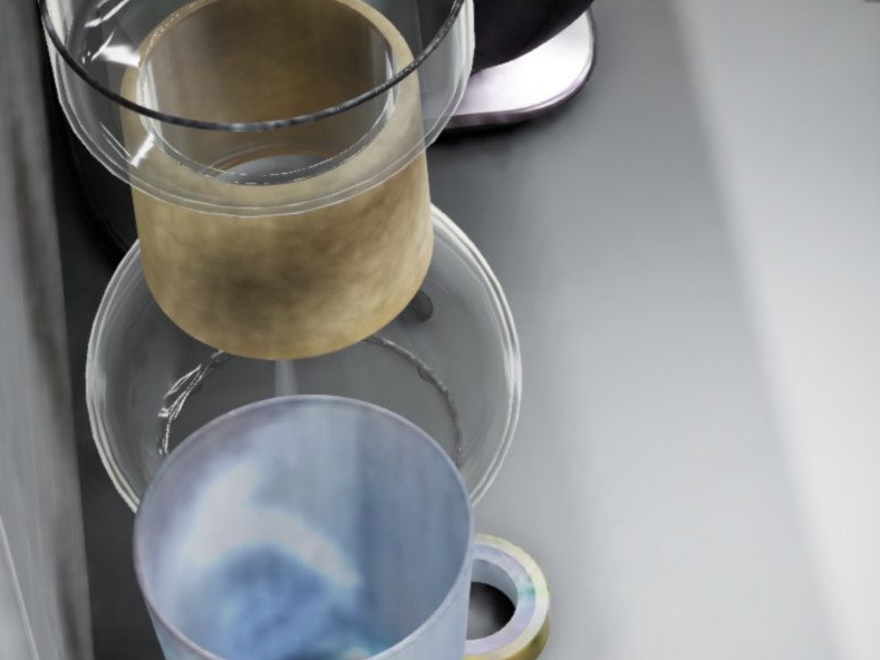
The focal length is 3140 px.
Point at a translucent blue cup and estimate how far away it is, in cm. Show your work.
Position in the image: (312, 539)
Endpoints: (148, 612), (468, 612)
Apparent size = 468 - 148 = 320 px
Actual size ≈ 8.3 cm
Distance from the camera = focal length · actual size / apparent size = 3140 · 8.3 / 320 = 81.4 cm
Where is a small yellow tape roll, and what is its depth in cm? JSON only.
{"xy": [513, 647], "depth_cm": 91.6}
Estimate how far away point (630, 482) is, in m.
0.963
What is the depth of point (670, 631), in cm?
93.0
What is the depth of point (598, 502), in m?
0.960
